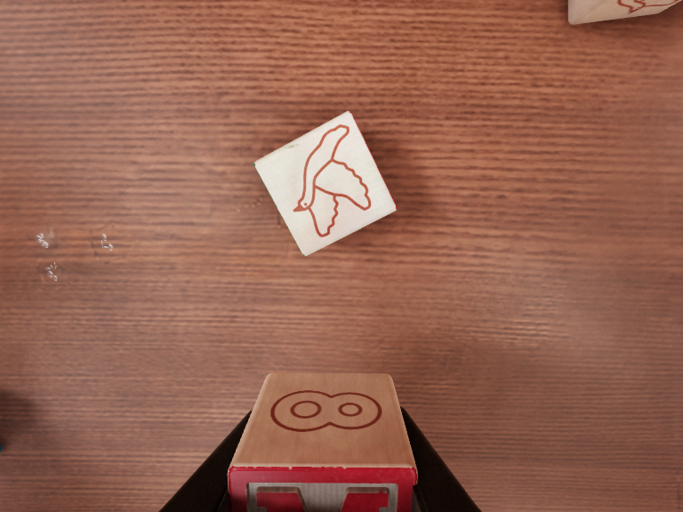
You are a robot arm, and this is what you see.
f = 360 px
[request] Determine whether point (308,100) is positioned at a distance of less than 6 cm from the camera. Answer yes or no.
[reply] No
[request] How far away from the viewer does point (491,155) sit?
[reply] 12.5 cm
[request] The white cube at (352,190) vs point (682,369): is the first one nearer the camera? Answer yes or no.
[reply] Yes
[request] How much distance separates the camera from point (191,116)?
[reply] 12.4 cm
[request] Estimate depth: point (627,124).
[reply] 12.3 cm
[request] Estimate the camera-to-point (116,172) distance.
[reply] 12.8 cm
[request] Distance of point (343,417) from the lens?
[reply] 6.8 cm
